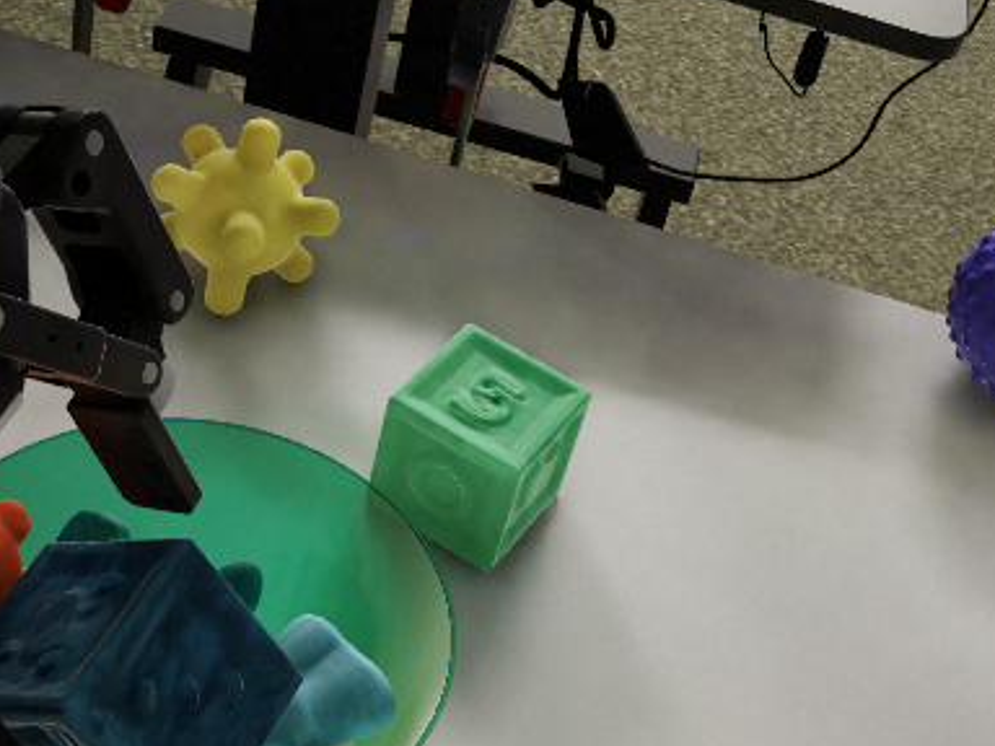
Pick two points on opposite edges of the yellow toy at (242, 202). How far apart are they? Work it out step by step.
Actual span: about 6.8 cm
Opposite edges: (201, 124), (283, 279)
Span in pixels = sqrt((283 - 201)^2 + (279 - 124)^2) = 175 px
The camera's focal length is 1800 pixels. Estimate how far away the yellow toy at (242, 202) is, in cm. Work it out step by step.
Distance = focal length * actual span / span in pixels = 1800 * 6.8 / 175 = 69.9 cm
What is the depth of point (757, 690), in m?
0.644
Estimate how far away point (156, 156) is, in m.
0.765
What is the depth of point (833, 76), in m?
2.221
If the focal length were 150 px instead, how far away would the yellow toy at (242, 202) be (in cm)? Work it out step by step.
Distance = focal length * actual span / span in pixels = 150 * 6.8 / 175 = 5.8 cm
